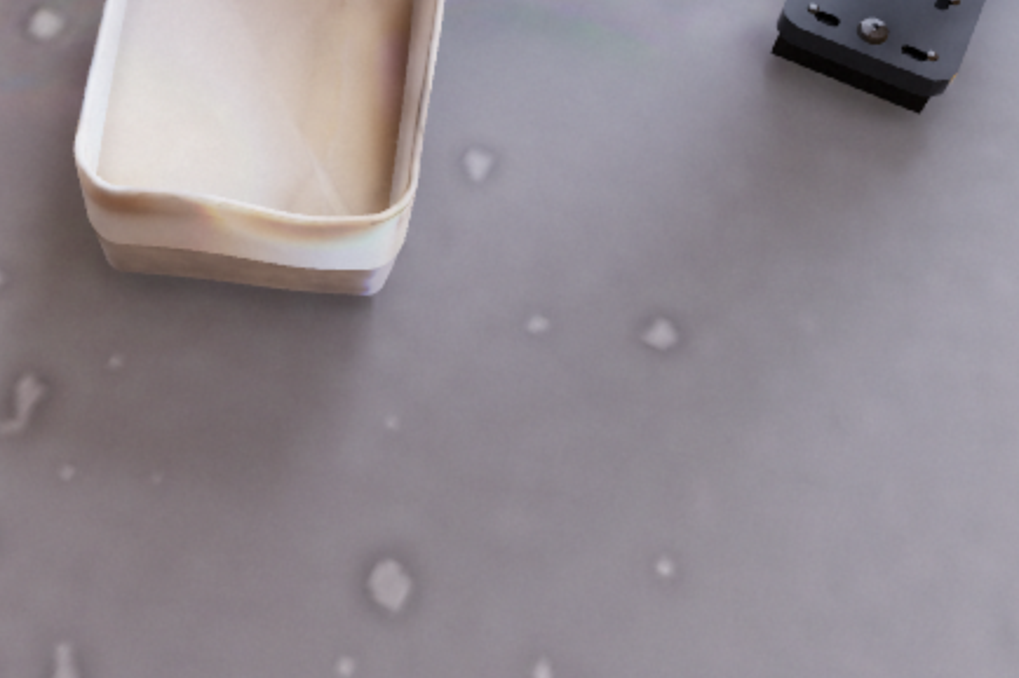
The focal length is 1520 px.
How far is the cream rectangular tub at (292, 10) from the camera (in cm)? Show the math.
Actual size ≈ 11.7 cm
Opposite edges: (96, 41), (430, 89)
Size in the image = sqrt((430 - 96)^2 + (89 - 41)^2) = 337 px
Distance = focal length * actual size / size in the image = 1520 * 11.7 / 337 = 52.8 cm
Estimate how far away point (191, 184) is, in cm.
53.3
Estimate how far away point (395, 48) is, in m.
0.585
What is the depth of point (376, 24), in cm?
58.8
